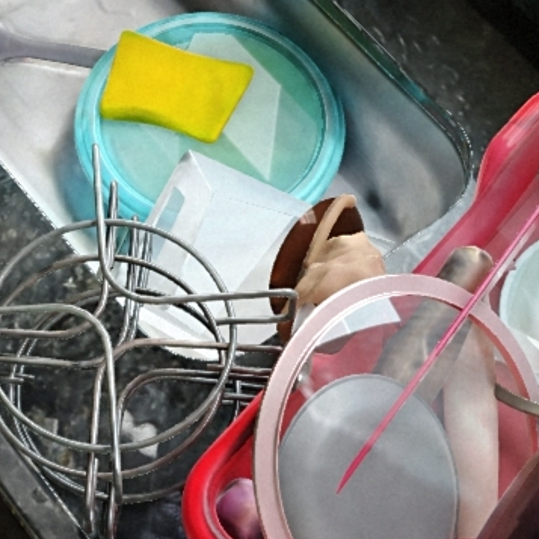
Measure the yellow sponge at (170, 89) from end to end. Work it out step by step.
Real size ≈ 10.5 cm
Edge pixels: (110, 72), (235, 108)
Apparent size = √((235 − 110)² + (108 − 72)²) = 130 px
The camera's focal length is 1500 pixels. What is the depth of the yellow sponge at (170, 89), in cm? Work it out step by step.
Distance = focal length × real size / apparent size = 1500 × 10.5 / 130 = 121.2 cm
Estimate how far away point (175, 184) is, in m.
1.130
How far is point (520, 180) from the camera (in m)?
1.011
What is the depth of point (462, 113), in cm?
111.3
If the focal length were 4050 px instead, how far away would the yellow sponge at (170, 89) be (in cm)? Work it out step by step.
Distance = focal length × real size / apparent size = 4050 × 10.5 / 130 = 327.1 cm
